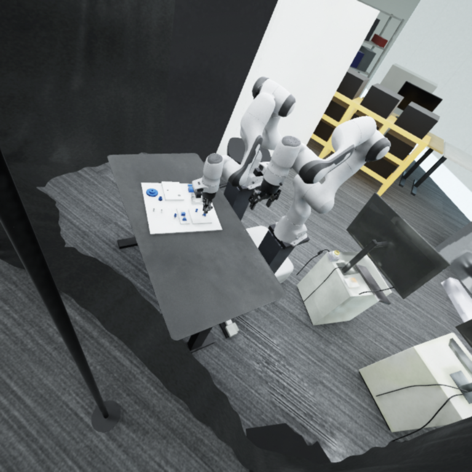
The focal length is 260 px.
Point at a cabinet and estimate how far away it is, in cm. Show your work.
Pixel: (387, 376)
Edge pixels: (376, 404), (463, 367)
Size in pixels = sqrt((463 - 376)^2 + (404 - 367)^2) = 95 px
Actual size ≈ 60.0 cm
Distance from the camera = focal length * actual size / size in pixels = 260 * 60.0 / 95 = 164.2 cm
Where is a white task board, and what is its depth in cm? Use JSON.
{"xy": [180, 201], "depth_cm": 148.6}
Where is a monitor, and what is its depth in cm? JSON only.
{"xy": [419, 263], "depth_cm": 149.8}
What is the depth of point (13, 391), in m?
1.325
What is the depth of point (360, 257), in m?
1.705
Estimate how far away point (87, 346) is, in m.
1.549
